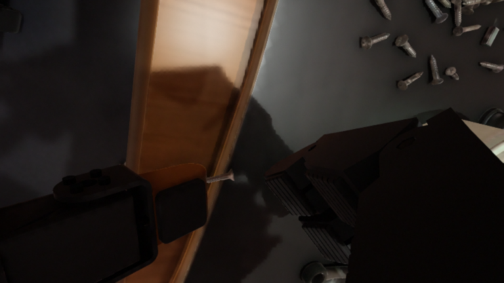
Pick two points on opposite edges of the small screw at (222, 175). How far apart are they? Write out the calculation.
True span ≈ 1.3 cm
Edge pixels: (210, 177), (233, 174)
Span in the image = √((233 - 210)² + (177 - 174)²) = 23 px
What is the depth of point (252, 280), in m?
0.181
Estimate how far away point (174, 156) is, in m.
0.145
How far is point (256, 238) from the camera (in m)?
0.170
